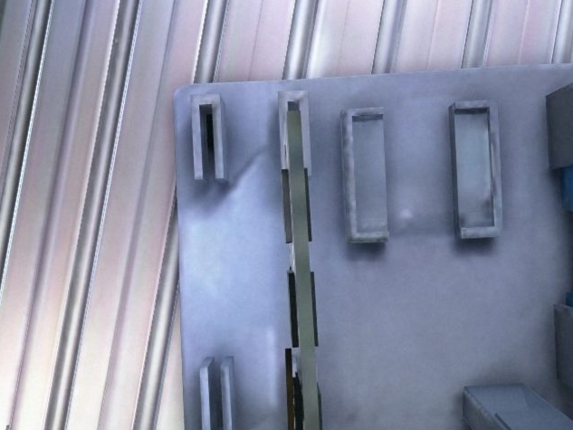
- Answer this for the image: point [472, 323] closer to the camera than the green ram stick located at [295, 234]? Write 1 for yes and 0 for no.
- 0
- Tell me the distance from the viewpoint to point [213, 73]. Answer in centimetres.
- About 31.4 centimeters from the camera.
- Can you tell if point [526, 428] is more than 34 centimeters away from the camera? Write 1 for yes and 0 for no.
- 0
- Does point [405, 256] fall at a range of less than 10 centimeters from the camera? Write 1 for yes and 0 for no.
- 0
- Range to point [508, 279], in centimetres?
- 29.7 centimeters.
